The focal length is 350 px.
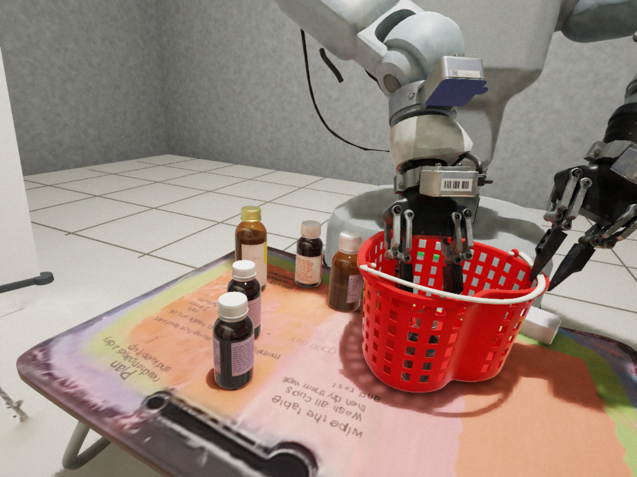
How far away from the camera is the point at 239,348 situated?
351 millimetres

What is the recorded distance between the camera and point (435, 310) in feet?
1.080

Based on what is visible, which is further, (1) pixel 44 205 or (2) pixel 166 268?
(1) pixel 44 205

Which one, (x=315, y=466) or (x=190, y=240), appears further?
(x=190, y=240)

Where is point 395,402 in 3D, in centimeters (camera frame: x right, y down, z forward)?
(8.0, 17.1, 36.8)

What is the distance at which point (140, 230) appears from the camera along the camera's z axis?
1471mm

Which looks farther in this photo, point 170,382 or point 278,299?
point 278,299

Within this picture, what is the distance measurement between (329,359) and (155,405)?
19.1 cm

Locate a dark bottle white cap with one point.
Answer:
(308, 269)

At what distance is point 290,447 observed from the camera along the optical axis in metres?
0.312

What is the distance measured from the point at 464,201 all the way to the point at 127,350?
2.545ft

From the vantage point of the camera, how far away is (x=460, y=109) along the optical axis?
678 mm

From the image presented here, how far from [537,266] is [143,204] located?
183.3 centimetres

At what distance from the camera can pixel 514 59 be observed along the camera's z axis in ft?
1.983

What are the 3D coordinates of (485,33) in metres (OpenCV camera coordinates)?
(0.289, -0.355, 0.610)

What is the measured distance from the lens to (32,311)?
92.1cm

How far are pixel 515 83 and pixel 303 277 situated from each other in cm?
50.5

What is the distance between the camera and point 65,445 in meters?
0.587

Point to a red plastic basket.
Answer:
[487, 310]
